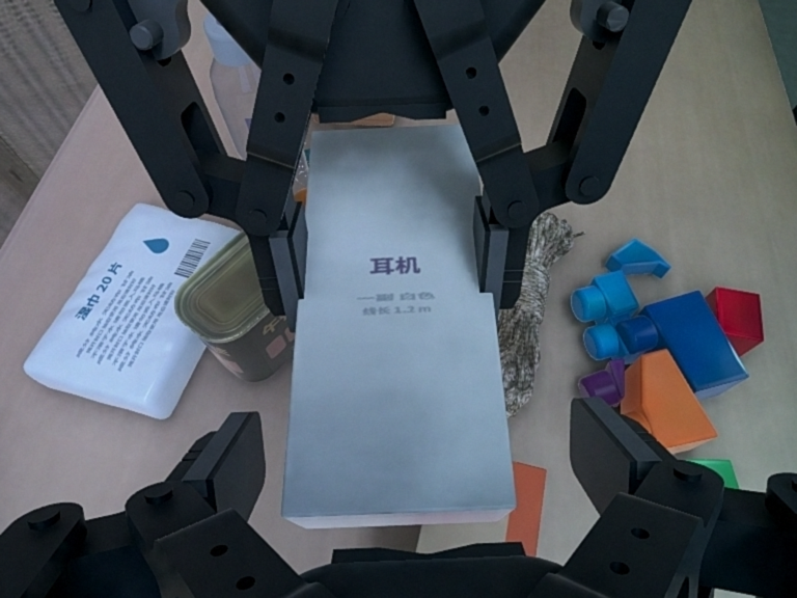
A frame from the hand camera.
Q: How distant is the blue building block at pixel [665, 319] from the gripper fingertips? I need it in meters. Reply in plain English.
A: 0.281 meters from the fingertips.
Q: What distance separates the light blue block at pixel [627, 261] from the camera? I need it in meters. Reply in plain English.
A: Maybe 0.415 meters.
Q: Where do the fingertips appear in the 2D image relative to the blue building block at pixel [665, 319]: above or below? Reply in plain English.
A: In the 2D image, the fingertips are below the blue building block at pixel [665, 319].
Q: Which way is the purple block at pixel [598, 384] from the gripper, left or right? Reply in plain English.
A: Right for the purple block at pixel [598, 384].
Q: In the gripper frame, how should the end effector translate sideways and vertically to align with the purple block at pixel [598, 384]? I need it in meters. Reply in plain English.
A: Aligning the claw with the purple block at pixel [598, 384] in the gripper's own frame takes 0.132 meters to the right and 0.065 meters down.
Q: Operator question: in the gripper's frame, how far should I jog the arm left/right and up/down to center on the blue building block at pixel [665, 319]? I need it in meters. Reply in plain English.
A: The gripper should go 0.181 meters to the right and 0.022 meters down.
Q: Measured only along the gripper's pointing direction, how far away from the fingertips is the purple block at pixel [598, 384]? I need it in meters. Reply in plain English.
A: Something like 0.200 meters.
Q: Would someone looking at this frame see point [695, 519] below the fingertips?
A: Yes.
